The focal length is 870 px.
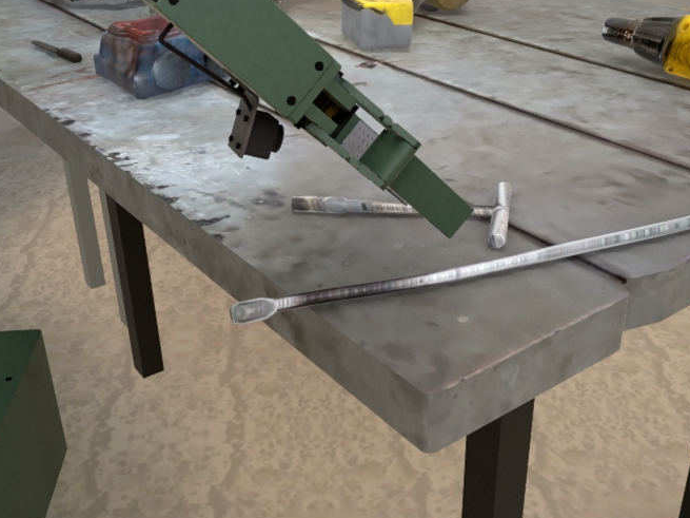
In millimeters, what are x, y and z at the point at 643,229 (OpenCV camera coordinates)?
(211, -21, 615)

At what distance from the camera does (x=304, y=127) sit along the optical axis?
0.49 metres

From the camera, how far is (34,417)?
1454mm

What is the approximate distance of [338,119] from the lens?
492 mm

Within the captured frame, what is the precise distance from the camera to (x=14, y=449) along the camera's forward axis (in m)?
1.35

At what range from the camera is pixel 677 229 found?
0.62 metres

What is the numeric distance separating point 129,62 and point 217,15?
0.55 metres

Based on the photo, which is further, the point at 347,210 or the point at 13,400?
the point at 13,400

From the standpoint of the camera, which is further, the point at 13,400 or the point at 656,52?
the point at 13,400

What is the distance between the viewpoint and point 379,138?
493 millimetres

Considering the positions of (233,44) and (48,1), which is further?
(48,1)

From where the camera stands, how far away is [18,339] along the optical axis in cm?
149.9

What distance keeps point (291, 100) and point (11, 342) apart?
1193 millimetres

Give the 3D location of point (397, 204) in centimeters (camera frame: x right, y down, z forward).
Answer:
(4.0, -4.2, 66.2)

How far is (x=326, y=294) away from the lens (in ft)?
1.79

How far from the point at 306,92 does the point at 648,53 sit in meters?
0.63

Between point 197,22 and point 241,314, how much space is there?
183mm
